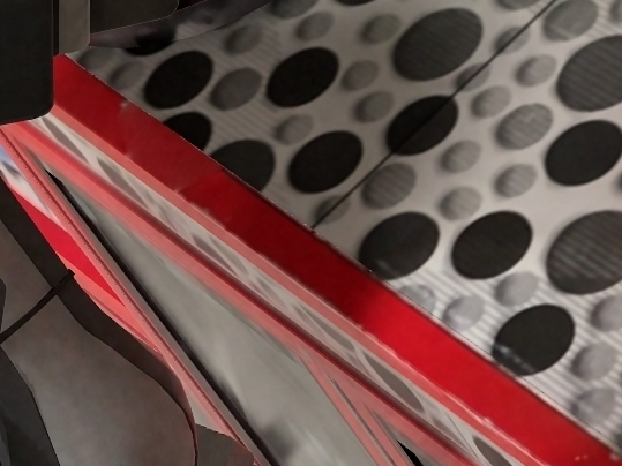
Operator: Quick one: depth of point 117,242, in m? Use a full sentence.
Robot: The distance from the camera to point 117,242 comes out to 1.71m.
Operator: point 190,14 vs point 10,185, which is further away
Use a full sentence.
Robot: In terms of distance to the camera, between point 190,14 and point 10,185 the larger belongs to point 10,185.
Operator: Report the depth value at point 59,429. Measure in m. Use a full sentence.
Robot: From where the picture was taken, point 59,429 is about 1.17m away.
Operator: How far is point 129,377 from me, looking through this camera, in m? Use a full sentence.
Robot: From where the picture was taken, point 129,377 is about 1.19m away.
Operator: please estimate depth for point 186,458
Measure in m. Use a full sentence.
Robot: From the viewpoint of this photo, point 186,458 is 1.21m away.
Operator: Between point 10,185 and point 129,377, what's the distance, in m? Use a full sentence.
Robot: The vector from point 10,185 to point 129,377 has a length of 0.82m.
